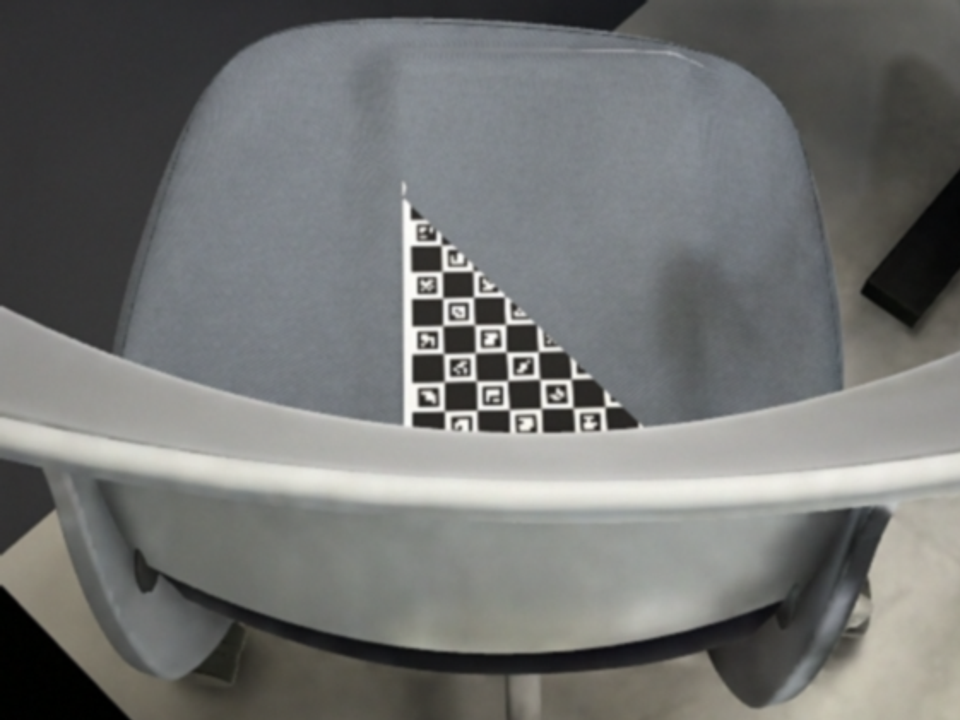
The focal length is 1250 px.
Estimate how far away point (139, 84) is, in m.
1.410
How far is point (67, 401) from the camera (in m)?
0.396
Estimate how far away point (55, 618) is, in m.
1.158
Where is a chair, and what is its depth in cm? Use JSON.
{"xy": [213, 435], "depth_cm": 39.3}
